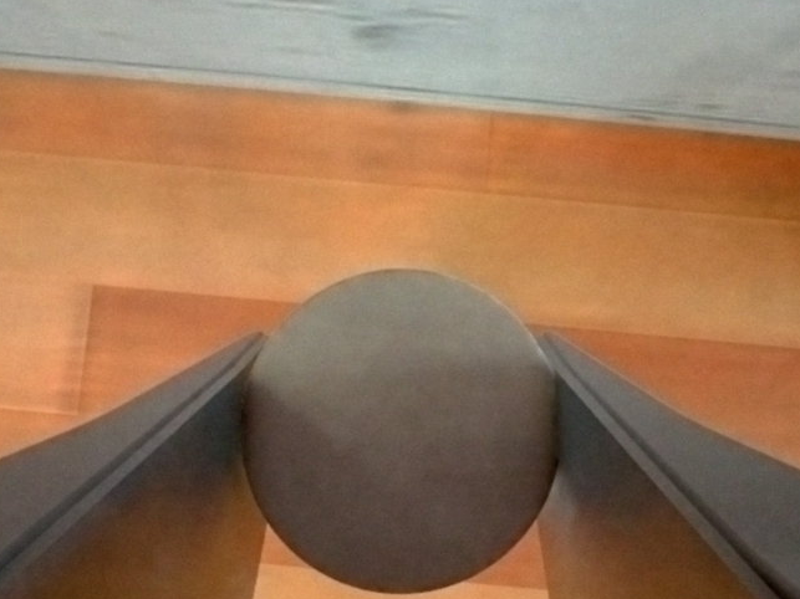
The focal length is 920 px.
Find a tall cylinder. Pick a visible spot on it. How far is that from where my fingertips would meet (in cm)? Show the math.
Where the fingertips would meet: pixel (393, 359), depth ≈ 10.6 cm
Tall cylinder: pixel (418, 370), depth ≈ 8.4 cm
Forward = object depth - fingertip depth = 8.4 - 10.6 = -2.2 cm
Right of the fingertips ≈ 0.3 cm
Down from the fingertips ≈ -0.2 cm
Distance = √(forward² + right² + down²) = √((-2.2)² + 0.3² + (-0.2)²) = 2.2 cm
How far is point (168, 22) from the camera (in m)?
0.172
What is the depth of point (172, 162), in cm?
21.8
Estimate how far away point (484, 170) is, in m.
0.218
